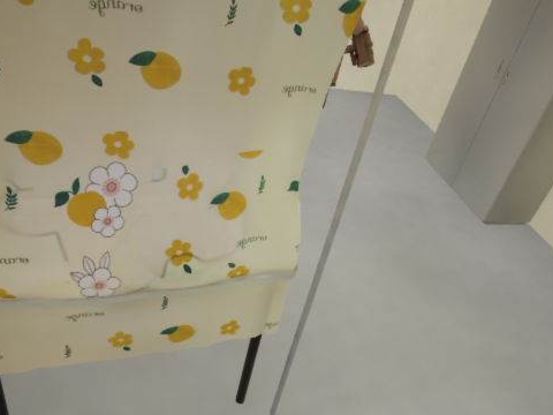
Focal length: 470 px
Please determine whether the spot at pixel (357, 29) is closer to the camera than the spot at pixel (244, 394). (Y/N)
Y.
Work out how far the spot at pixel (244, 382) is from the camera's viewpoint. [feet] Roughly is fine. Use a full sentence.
By my estimate, the spot at pixel (244, 382) is 6 ft from the camera.
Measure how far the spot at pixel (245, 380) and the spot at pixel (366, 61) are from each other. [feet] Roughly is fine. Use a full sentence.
The direct distance between the spot at pixel (245, 380) and the spot at pixel (366, 61) works out to 4 ft.
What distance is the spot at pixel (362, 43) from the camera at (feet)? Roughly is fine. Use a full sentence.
The estimated depth of the spot at pixel (362, 43) from the camera is 6 ft.
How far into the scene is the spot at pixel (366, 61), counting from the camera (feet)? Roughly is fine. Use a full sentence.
The spot at pixel (366, 61) appears at a camera distance of 6 ft.
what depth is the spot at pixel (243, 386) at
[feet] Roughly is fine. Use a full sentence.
Seen from the camera, the spot at pixel (243, 386) lies at a depth of 6 ft.
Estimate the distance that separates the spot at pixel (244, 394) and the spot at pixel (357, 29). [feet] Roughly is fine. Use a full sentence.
A string stretched from the spot at pixel (244, 394) to the spot at pixel (357, 29) would measure 5 ft.
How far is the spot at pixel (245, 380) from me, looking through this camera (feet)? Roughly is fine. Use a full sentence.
The distance from the camera to the spot at pixel (245, 380) is 6 ft.
